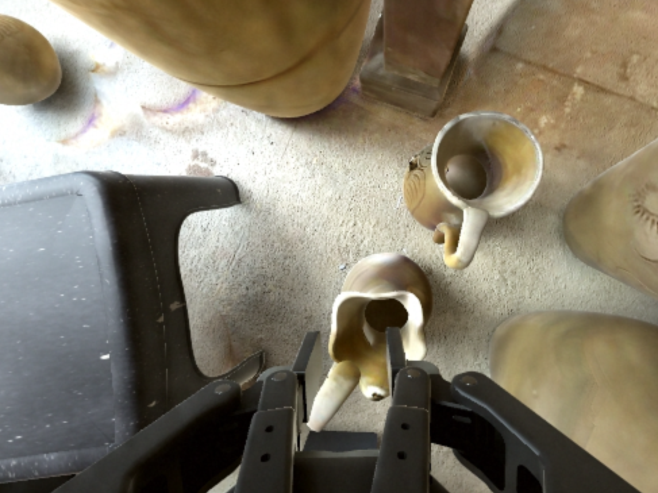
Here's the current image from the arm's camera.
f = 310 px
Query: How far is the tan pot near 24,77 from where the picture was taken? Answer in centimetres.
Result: approx. 61.8 centimetres
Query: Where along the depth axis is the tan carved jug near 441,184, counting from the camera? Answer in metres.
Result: approx. 0.338 metres
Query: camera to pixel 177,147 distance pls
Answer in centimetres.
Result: approx. 66.1 centimetres
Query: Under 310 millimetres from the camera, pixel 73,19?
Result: nope
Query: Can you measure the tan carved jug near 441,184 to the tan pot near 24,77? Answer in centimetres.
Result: approx. 78.3 centimetres
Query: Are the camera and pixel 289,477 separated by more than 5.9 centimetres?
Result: yep
